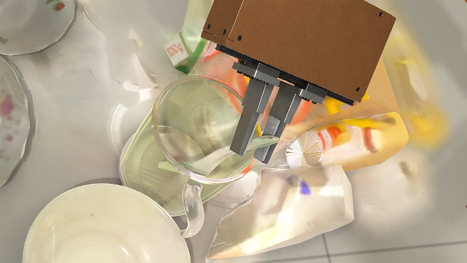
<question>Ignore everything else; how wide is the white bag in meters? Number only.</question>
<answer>0.084</answer>
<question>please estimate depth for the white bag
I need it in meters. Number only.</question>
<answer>0.838</answer>
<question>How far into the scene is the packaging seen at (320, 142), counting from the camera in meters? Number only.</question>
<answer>0.865</answer>
